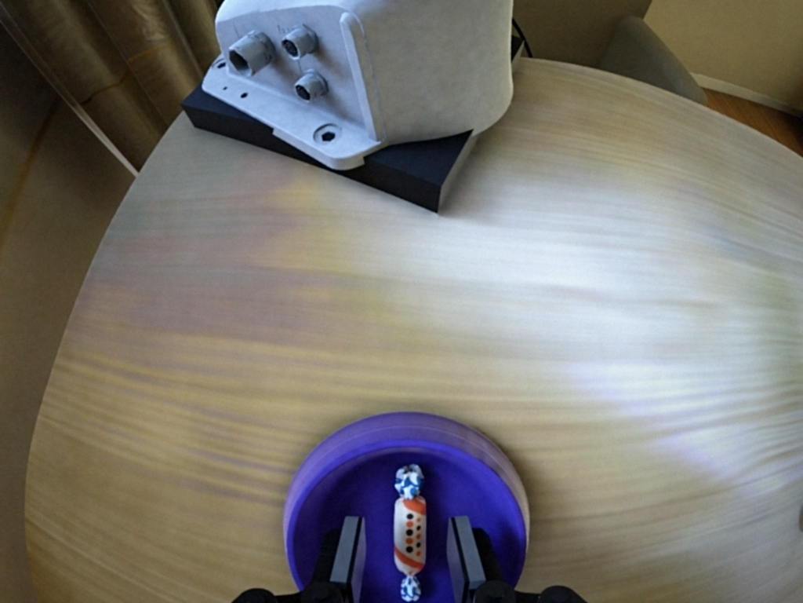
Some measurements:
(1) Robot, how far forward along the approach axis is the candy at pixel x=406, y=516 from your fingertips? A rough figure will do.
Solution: Roughly 2 cm
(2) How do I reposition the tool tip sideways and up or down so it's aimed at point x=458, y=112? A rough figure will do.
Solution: Right 3 cm, up 19 cm
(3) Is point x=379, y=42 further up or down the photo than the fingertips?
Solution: Up
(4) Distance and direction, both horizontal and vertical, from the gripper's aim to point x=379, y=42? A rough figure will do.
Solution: Left 1 cm, up 20 cm
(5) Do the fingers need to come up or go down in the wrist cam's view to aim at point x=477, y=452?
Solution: Up
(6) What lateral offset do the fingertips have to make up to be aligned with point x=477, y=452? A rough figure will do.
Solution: Right 3 cm
